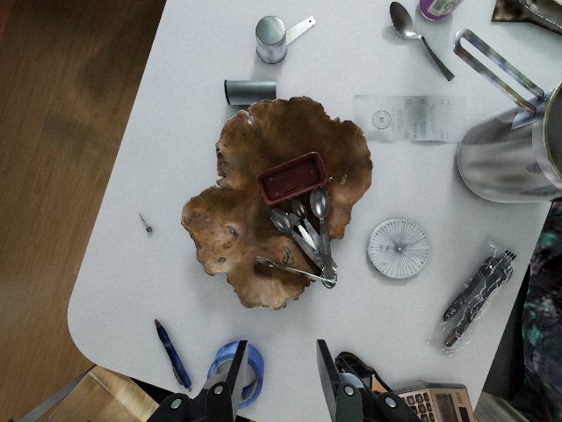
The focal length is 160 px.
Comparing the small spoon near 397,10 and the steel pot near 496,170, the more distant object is the small spoon.
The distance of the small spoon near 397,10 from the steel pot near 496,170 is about 12.0 in.
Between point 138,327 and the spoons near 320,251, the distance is 14.0 in.
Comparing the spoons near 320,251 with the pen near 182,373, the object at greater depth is the pen.
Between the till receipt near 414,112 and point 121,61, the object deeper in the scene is point 121,61.
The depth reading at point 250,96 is 10.4 in.
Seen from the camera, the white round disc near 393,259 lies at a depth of 11.1 in.
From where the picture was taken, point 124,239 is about 11.7 in away.
